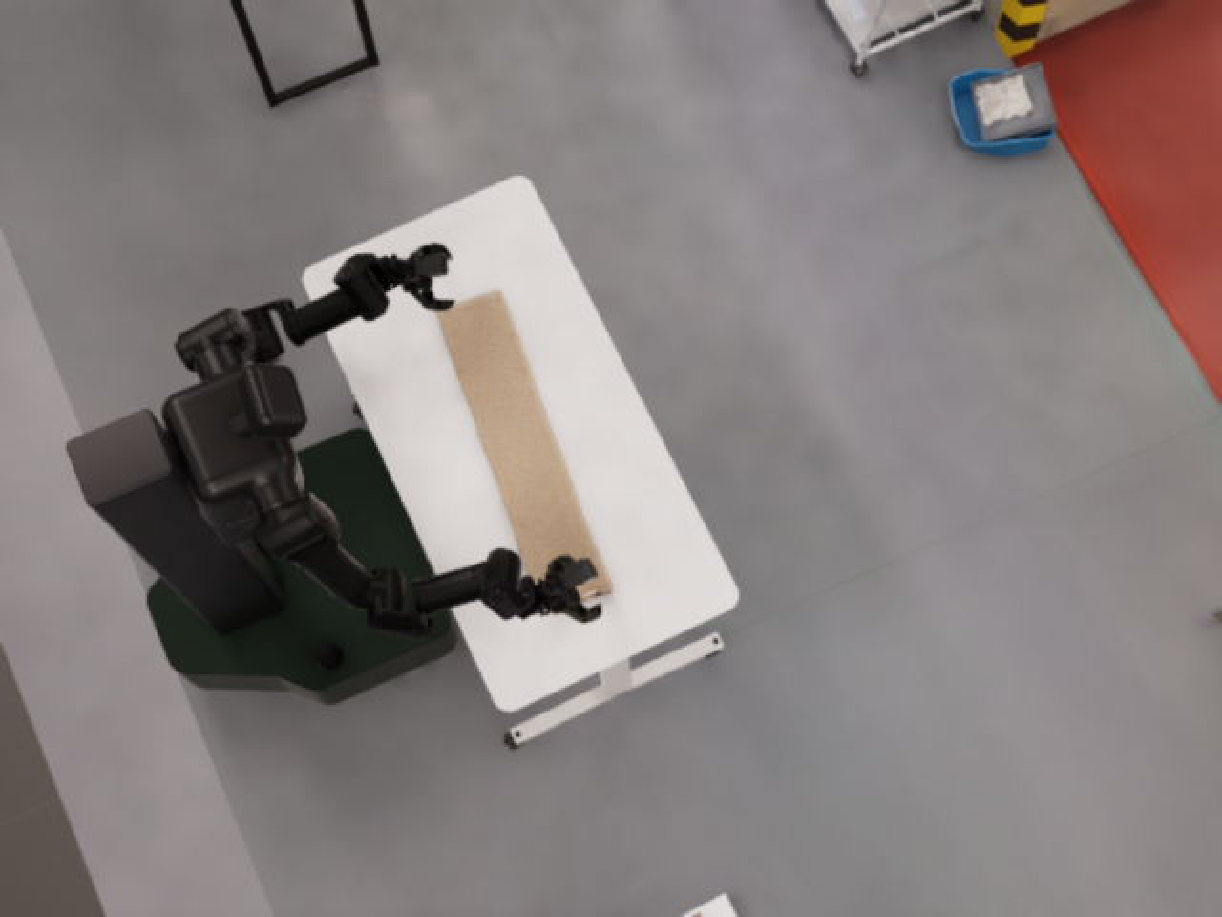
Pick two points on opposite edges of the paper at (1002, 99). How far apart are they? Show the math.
True size ≈ 13.7 cm
Edges: (979, 106), (1027, 93)
Size in pixels = √((1027 - 979)² + (106 - 93)²) = 50 px
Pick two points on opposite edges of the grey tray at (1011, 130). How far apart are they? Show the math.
True size ≈ 20.1 cm
Edges: (1003, 72), (1021, 137)
Size in pixels = √((1021 - 1003)² + (137 - 72)²) = 67 px
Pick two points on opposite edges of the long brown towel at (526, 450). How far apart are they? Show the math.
True size ≈ 16.8 cm
Edges: (488, 465), (556, 439)
Size in pixels = √((556 - 488)² + (465 - 439)²) = 73 px
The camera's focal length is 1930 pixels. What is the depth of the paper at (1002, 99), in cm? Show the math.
Distance from the camera = focal length · true size / size in pixels = 1930 · 13.7 / 50 = 528.8 cm
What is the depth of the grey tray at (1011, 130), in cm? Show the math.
Distance from the camera = focal length · true size / size in pixels = 1930 · 20.1 / 67 = 579.0 cm
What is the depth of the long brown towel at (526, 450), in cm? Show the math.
Distance from the camera = focal length · true size / size in pixels = 1930 · 16.8 / 73 = 444.2 cm
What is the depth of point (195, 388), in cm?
391.7
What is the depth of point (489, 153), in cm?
559.2
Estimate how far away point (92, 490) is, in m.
3.772
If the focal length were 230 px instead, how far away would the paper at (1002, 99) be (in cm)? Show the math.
Distance from the camera = focal length · true size / size in pixels = 230 · 13.7 / 50 = 63.0 cm
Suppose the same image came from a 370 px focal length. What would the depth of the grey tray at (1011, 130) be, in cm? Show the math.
Distance from the camera = focal length · true size / size in pixels = 370 · 20.1 / 67 = 111.0 cm
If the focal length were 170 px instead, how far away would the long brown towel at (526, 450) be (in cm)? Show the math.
Distance from the camera = focal length · true size / size in pixels = 170 · 16.8 / 73 = 39.1 cm
